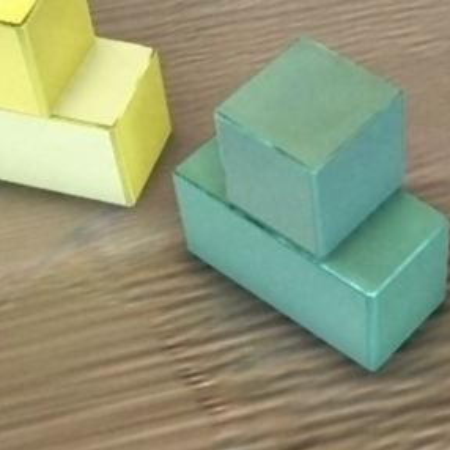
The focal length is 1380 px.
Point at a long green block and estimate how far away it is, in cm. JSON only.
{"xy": [387, 269], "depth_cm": 30.1}
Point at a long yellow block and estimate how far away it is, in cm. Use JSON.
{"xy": [125, 85], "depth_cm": 33.7}
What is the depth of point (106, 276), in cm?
34.0
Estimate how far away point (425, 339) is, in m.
0.33
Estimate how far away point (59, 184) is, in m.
0.35
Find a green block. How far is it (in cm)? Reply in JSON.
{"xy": [320, 180], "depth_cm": 28.2}
